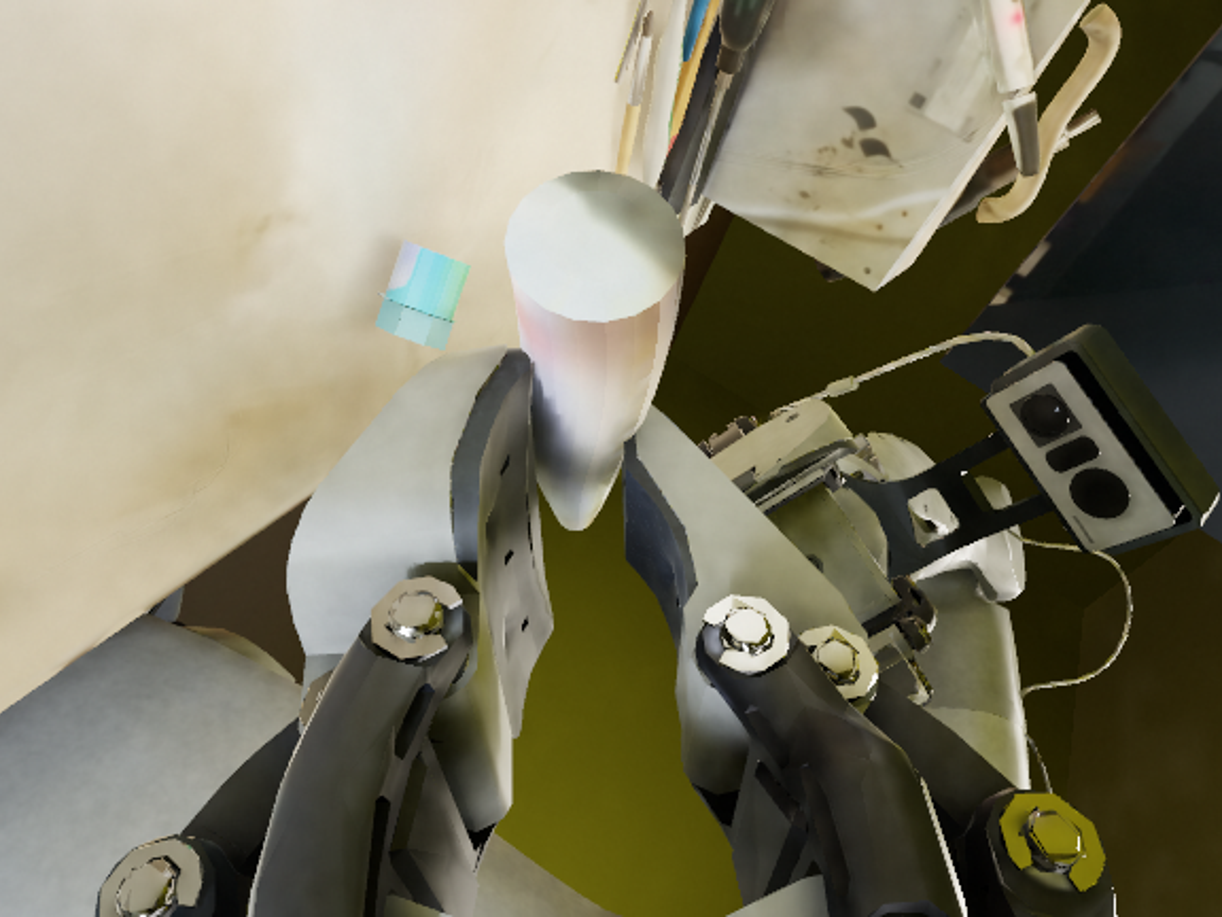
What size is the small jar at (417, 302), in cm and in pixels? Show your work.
True size ≈ 3.2 cm
Endpoints: (405, 337), (437, 253)
Apparent size = √((437 − 405)² + (337 − 253)²) = 90 px
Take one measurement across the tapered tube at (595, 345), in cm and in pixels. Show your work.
True size ≈ 1.6 cm
Endpoints: (528, 355), (672, 335)
Apparent size = √((672 − 528)² + (355 − 335)²) = 145 px
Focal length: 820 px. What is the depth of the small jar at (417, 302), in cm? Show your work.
Depth = focal length × true size ÷ apparent size = 820 × 3.2 ÷ 90 = 29.2 cm
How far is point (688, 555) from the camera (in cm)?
9.9
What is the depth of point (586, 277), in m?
0.080
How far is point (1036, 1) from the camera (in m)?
0.447
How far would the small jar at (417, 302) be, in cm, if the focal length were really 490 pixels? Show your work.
Depth = focal length × true size ÷ apparent size = 490 × 3.2 ÷ 90 = 17.4 cm
